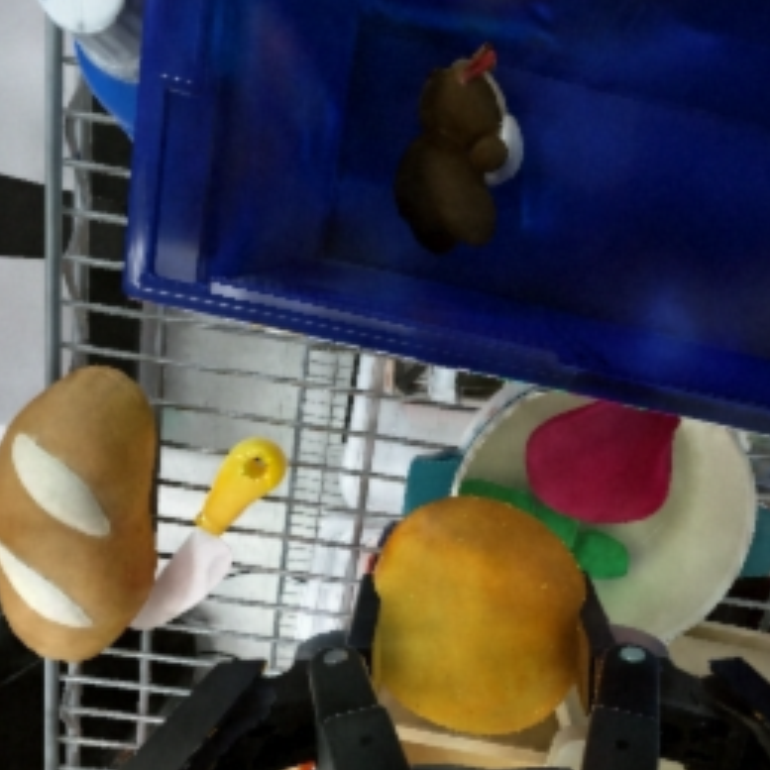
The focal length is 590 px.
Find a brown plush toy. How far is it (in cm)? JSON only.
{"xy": [450, 135], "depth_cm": 22.4}
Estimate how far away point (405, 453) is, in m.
0.721
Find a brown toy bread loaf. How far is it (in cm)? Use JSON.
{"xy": [55, 477], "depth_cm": 23.2}
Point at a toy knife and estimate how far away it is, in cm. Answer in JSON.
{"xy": [200, 560], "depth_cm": 29.4}
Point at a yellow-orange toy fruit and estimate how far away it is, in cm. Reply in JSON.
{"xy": [486, 572], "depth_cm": 14.5}
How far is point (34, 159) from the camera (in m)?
0.914
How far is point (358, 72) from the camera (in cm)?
24.2
